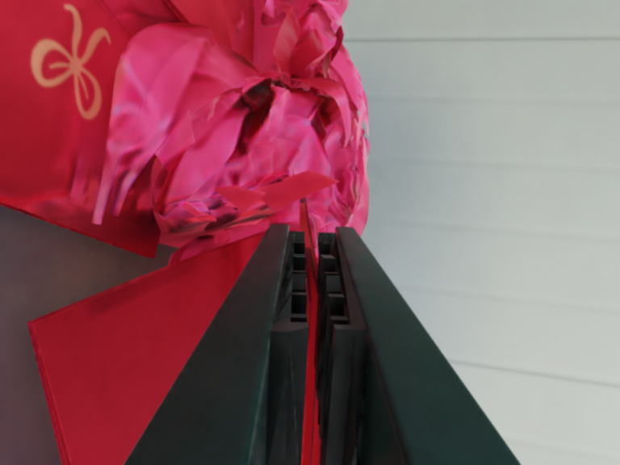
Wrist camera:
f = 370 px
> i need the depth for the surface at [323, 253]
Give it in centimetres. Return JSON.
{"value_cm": 6.9}
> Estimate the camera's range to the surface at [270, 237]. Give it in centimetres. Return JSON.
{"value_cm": 7.0}
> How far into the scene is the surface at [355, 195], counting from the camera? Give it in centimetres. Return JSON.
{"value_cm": 21.3}
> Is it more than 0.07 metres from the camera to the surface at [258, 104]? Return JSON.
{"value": true}
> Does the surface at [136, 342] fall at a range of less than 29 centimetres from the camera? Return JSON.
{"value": true}
